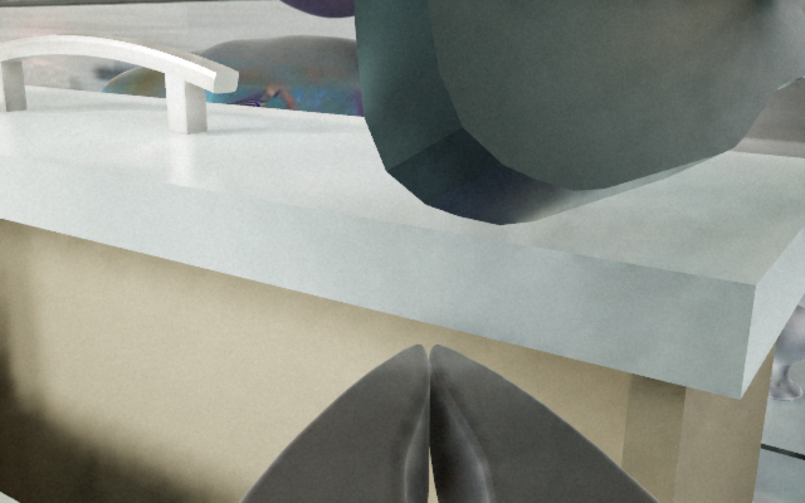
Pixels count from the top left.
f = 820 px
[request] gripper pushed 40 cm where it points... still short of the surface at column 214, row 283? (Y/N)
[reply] N.
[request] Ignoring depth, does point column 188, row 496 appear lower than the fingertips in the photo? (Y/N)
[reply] Y.
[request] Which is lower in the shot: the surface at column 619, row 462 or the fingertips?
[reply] The surface at column 619, row 462.
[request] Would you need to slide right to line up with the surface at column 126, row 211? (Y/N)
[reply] N.
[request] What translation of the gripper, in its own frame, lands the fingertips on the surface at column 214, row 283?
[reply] 8.5 cm left, 2.2 cm down, 20.1 cm forward.
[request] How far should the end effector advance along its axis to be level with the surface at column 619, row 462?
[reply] Approximately 10.4 cm.
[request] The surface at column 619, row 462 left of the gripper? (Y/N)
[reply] N.
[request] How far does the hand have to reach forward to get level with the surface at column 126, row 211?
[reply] About 4.9 cm.
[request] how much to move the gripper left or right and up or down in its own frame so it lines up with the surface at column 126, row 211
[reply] 7.0 cm left, 2.7 cm up.
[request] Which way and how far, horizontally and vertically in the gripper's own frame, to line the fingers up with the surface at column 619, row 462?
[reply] 6.5 cm right, 6.0 cm down.
